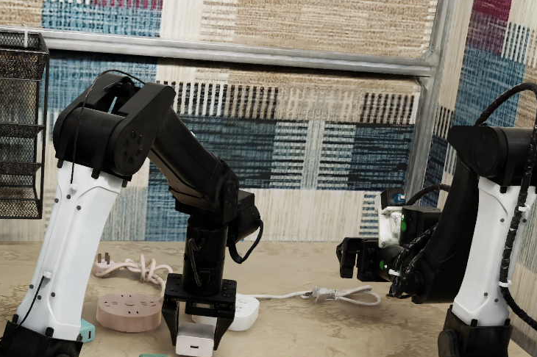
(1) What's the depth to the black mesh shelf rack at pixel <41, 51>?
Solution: 1.71 m
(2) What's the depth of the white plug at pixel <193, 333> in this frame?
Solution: 1.49 m
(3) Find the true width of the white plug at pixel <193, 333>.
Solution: 0.05 m
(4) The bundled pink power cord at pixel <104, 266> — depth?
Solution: 1.76 m
